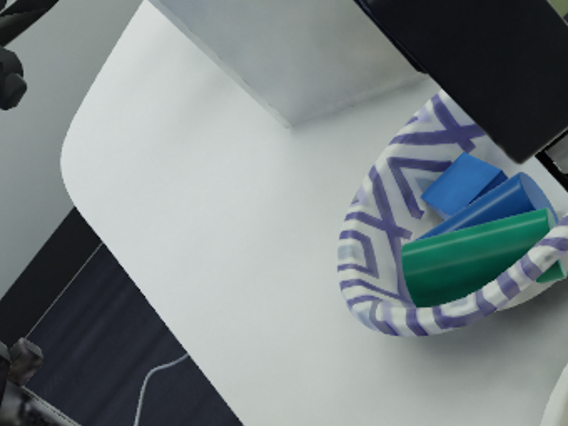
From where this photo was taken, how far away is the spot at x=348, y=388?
21.1 inches.

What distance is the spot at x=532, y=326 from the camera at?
18.8 inches.

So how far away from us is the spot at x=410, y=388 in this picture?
19.9 inches.

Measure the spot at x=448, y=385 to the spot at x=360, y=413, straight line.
1.9 inches.

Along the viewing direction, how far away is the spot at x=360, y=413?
20.5 inches.

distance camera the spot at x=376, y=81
26.5 inches.

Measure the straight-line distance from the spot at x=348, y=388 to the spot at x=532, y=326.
3.8 inches.

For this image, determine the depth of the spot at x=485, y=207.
19.4 inches.

